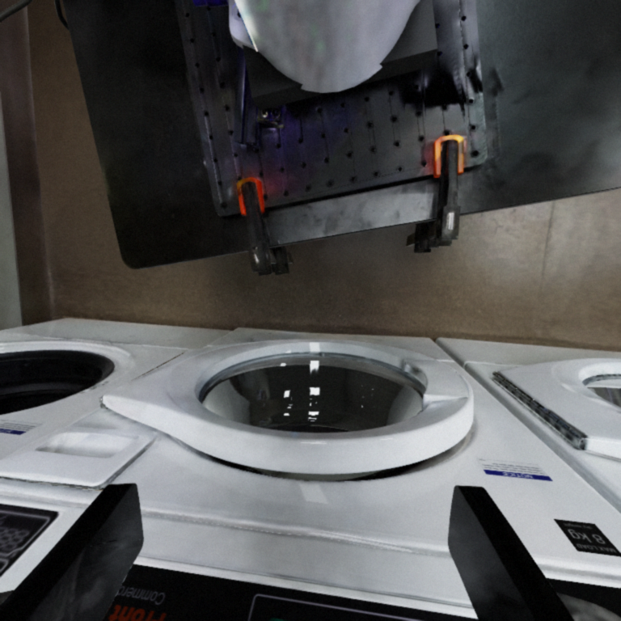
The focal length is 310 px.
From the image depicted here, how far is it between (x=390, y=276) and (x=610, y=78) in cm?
79.0

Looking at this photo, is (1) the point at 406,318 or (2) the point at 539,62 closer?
(2) the point at 539,62

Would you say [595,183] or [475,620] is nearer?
[475,620]

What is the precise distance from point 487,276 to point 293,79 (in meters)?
0.98

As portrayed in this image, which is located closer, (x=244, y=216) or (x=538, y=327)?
(x=244, y=216)

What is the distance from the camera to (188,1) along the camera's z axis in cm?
33.7

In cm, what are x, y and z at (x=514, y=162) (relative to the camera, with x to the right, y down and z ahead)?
(21.7, -15.7, 33.0)

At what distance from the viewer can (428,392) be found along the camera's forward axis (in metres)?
0.48

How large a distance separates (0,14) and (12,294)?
3.862ft

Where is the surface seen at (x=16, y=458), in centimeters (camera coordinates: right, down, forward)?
(-33.6, 16.8, 35.5)

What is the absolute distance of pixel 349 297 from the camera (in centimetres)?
111.8

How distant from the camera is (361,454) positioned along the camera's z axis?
35.2 centimetres

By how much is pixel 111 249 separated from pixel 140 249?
1.01 metres

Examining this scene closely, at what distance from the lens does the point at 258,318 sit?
117.7cm

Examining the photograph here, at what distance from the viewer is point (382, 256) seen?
108.3cm

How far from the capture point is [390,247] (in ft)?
3.53

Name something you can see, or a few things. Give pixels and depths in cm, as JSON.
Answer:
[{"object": "clamp", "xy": [445, 220], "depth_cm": 30.8}, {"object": "washing machine detergent drawer", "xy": [102, 456], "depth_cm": 39.3}, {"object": "washing machine door", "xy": [304, 425], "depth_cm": 72.7}]

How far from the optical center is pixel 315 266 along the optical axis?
1.12 metres
